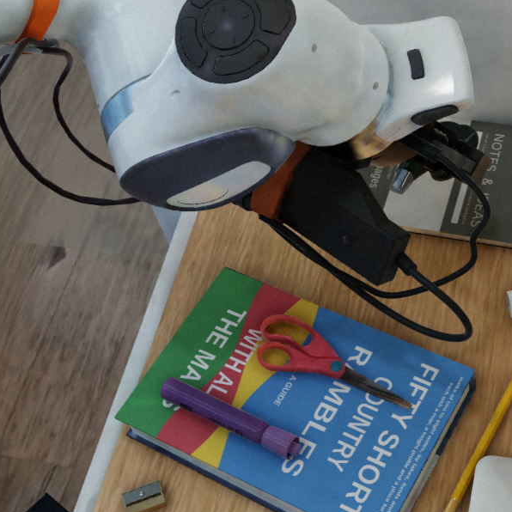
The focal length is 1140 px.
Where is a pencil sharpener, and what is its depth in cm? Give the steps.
Position in the image: (154, 492)
Edges: (124, 507), (164, 493)
Apparent size = √((164 - 124)² + (507 - 493)²) = 42 px
Real size ≈ 3.1 cm
Distance from the camera = focal length · real size / apparent size = 1140 · 3.1 / 42 = 84.1 cm
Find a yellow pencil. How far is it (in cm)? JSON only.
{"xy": [492, 423], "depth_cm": 87.5}
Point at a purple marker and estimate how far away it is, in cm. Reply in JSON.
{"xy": [198, 400], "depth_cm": 86.8}
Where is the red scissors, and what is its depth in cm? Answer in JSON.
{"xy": [313, 358], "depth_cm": 88.9}
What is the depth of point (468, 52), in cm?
99.3
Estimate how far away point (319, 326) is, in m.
0.92
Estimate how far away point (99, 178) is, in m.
2.05
